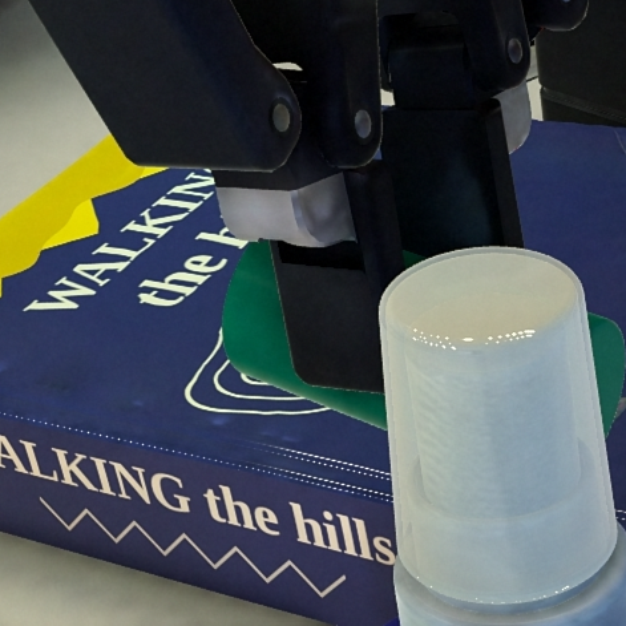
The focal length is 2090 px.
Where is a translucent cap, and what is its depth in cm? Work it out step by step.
Location: (468, 461)
Opposite edges: (471, 248), (515, 603)
Apparent size = √((515 − 471)² + (603 − 248)²) = 358 px
Real size ≈ 3.8 cm
Distance from the camera = focal length × real size / apparent size = 2090 × 3.8 / 358 = 22.2 cm
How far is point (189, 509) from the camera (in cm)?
49.9
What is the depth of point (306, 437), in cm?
48.5
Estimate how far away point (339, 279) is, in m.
0.32
